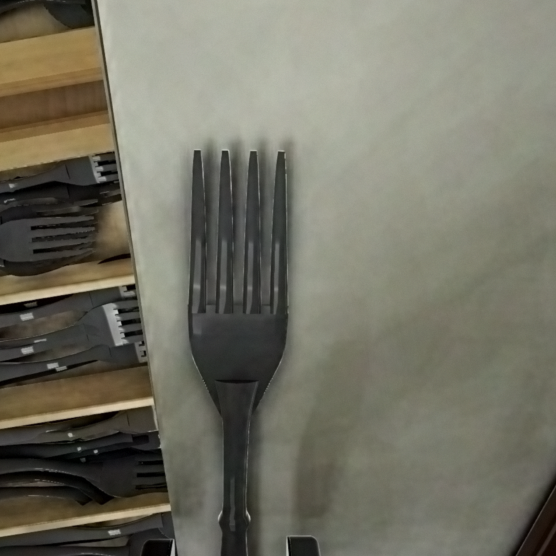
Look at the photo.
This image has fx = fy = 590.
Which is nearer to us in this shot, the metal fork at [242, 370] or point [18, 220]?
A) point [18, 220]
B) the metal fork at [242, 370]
B

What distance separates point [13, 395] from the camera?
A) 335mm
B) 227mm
A

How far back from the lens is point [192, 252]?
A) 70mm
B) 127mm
B

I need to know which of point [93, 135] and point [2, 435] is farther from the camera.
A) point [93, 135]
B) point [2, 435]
B

